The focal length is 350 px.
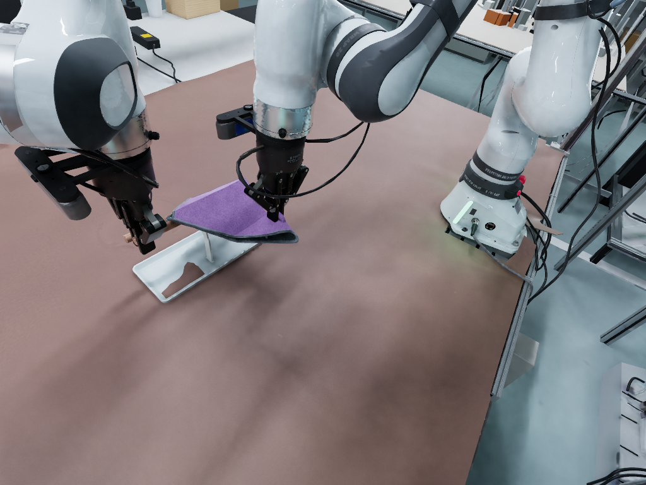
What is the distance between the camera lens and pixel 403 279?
0.76 m

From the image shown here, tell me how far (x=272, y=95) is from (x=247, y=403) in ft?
1.47

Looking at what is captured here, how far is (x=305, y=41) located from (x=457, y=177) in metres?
0.78

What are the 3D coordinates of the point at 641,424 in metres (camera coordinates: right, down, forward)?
(1.160, 0.662, 1.283)

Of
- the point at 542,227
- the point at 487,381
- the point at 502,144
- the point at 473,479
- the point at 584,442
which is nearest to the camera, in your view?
the point at 487,381

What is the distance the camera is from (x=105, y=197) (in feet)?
2.57

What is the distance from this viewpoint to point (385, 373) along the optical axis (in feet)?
1.99

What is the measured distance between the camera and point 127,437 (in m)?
0.48

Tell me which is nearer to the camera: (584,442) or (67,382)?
(67,382)

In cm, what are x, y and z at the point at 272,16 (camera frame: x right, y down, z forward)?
(-5.7, -25.3, 39.5)

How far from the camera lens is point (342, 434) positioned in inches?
20.82

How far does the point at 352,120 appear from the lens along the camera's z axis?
1208 mm

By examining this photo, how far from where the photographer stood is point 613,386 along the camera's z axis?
4.702 ft

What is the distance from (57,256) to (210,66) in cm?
96.5

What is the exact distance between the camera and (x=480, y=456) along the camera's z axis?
1.24 m

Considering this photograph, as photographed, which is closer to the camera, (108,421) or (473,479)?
(108,421)

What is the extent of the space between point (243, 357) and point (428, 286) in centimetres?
40.6
